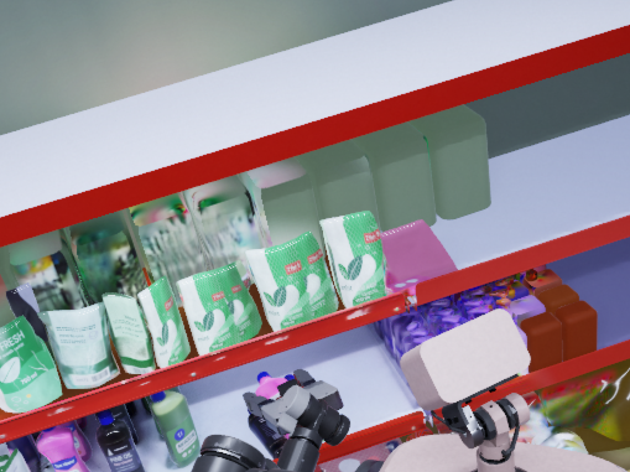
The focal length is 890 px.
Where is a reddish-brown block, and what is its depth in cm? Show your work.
Pixel: (546, 330)
Opposite edges: (538, 314), (548, 366)
Span in the image = √((548 - 538)² + (366 - 314)²) = 53 px
True span ≈ 11.8 cm
Depth = focal length · true span / span in the image = 890 · 11.8 / 53 = 198.2 cm
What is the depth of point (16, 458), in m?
1.920
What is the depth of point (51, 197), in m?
1.564
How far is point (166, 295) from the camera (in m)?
1.673
